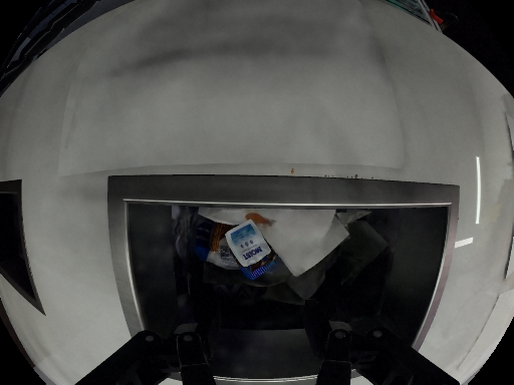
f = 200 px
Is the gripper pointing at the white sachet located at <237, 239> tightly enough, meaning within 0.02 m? No.
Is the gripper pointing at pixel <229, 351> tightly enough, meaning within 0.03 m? No.
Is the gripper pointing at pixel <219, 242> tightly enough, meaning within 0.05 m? No.
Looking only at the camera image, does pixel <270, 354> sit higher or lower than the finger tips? Lower.
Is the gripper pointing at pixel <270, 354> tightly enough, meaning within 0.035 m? No.
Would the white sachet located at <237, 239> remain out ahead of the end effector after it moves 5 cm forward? Yes.
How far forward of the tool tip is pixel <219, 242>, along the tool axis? 16.5 cm.
